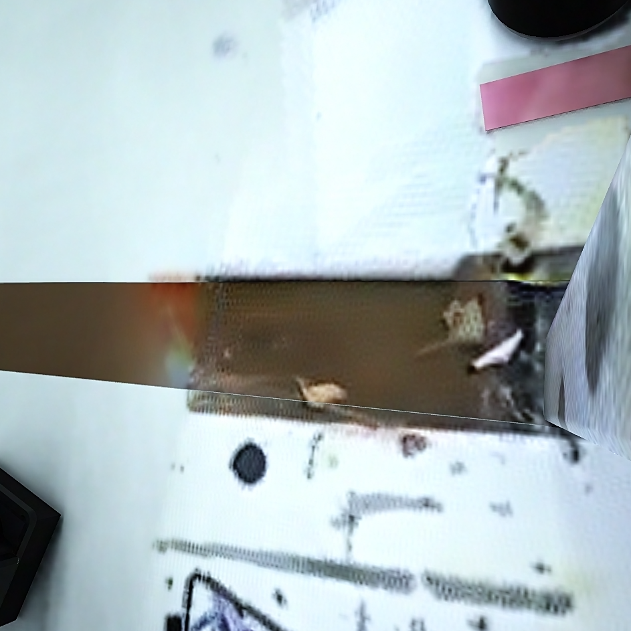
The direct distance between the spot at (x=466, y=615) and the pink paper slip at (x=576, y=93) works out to 20.4 centimetres.
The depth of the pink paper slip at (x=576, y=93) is 20.8 centimetres.
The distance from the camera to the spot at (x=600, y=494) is 18.4 centimetres.
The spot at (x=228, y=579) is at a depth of 22.8 centimetres.
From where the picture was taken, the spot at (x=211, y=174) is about 26.7 centimetres away.
